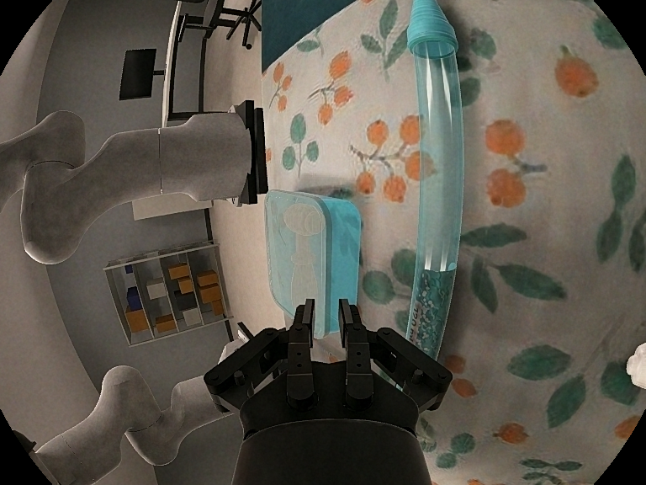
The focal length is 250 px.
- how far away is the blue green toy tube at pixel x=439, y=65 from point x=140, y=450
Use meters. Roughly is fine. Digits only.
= 0.72
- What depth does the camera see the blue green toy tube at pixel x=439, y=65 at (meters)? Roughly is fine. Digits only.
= 0.10
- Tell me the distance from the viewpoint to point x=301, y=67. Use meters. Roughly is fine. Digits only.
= 0.24
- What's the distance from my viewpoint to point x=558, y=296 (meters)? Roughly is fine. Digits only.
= 0.10
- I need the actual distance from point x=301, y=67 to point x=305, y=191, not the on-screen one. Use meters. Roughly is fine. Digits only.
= 0.15
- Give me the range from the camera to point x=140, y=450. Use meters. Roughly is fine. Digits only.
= 0.29
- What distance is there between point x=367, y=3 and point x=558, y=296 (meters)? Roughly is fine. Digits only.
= 0.26
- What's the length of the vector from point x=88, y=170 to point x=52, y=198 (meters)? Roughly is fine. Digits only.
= 0.06
